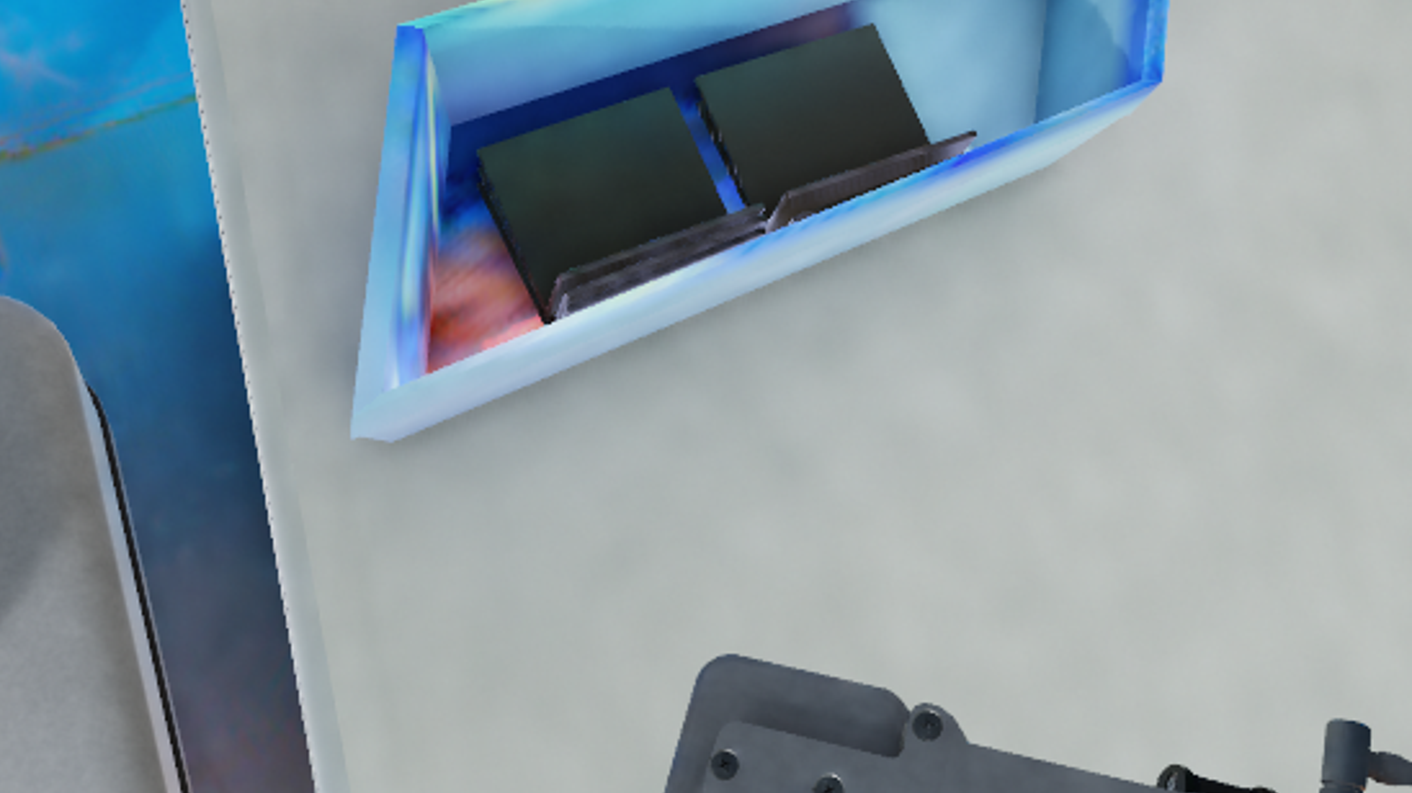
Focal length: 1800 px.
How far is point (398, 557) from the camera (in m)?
0.627
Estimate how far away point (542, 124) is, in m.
0.686
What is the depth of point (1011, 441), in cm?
68.5
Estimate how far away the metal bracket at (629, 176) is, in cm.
70.0
